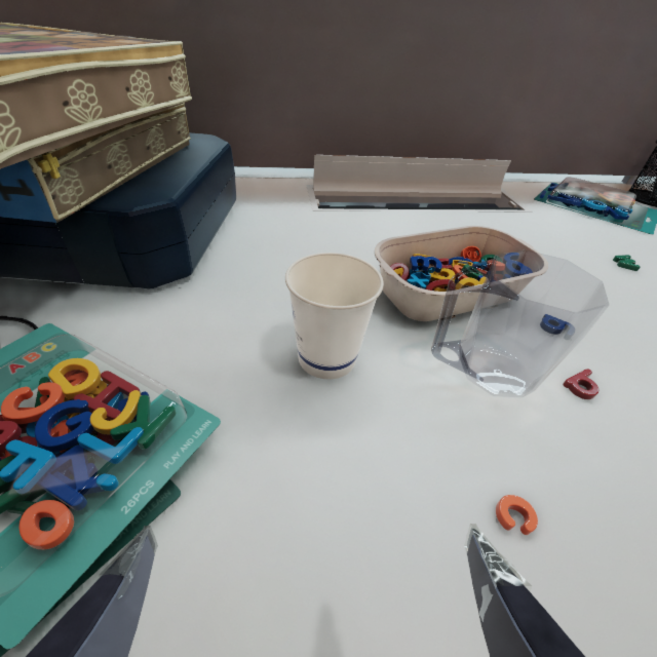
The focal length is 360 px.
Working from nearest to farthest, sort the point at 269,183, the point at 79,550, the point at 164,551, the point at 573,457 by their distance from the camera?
the point at 79,550
the point at 164,551
the point at 573,457
the point at 269,183

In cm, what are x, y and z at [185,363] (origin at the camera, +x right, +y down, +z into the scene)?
(-12.4, 3.1, 31.0)

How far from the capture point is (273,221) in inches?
20.65

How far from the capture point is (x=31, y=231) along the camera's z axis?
33.5cm

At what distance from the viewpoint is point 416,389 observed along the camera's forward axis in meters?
0.31

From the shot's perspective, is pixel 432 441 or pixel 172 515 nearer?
pixel 172 515

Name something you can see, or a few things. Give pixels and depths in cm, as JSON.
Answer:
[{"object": "white paper cup", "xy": [332, 322], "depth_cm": 25.6}, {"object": "clear container", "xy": [517, 304], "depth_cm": 24.4}]

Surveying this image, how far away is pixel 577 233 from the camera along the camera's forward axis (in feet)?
1.85

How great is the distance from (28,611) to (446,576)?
20.8cm

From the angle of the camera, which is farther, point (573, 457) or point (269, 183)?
point (269, 183)

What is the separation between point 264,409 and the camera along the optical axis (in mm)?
281

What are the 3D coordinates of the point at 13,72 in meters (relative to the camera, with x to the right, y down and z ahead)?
(-0.201, -0.163, 0.229)

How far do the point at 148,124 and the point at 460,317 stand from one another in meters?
0.39

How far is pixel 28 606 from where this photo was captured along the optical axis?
165 millimetres

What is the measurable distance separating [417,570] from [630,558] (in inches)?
5.24

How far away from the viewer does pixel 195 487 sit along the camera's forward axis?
0.23 metres

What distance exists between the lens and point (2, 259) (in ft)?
1.17

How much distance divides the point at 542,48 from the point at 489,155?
16.4cm
